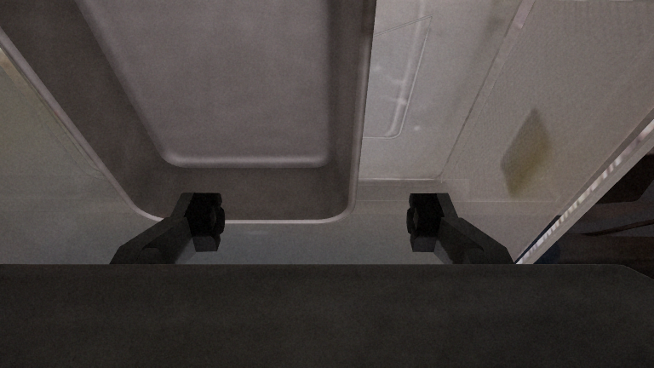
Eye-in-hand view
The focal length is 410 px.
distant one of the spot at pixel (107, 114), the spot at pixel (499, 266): spot at pixel (107, 114)
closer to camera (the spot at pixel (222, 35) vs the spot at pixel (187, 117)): spot at pixel (222, 35)
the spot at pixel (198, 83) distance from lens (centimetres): 28.9
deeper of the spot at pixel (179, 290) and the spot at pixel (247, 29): spot at pixel (247, 29)
